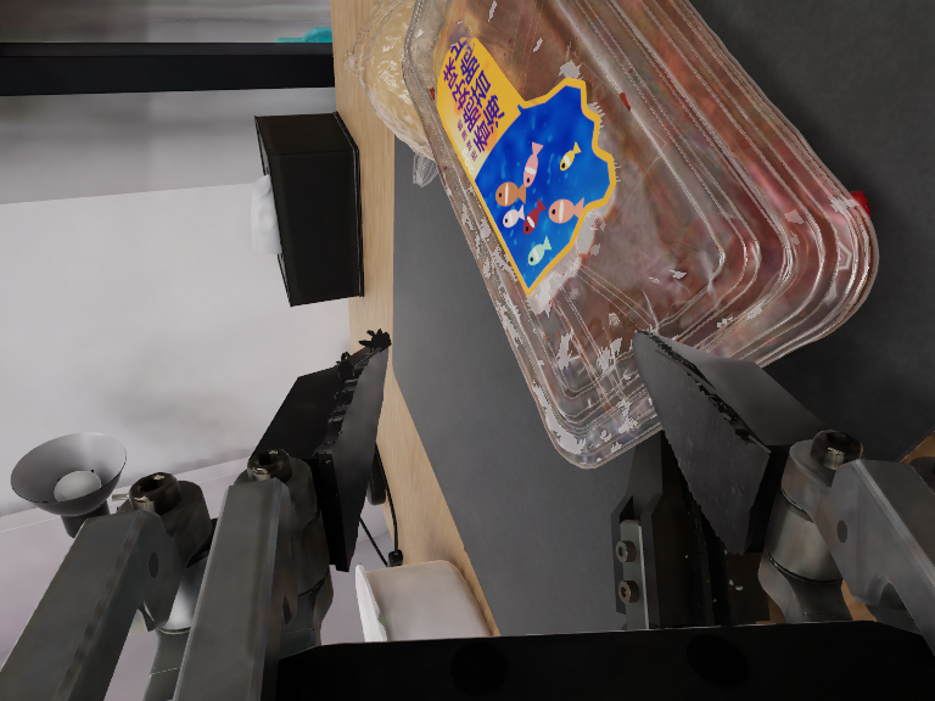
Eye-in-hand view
max dimension of the black tissue box @ (303, 160):
0.22 m
camera proximity the black tissue box @ (303, 160) vs the black desk lamp @ (78, 460):
the black tissue box
the black desk lamp @ (78, 460) → the black tissue box @ (303, 160) length:
0.54 m
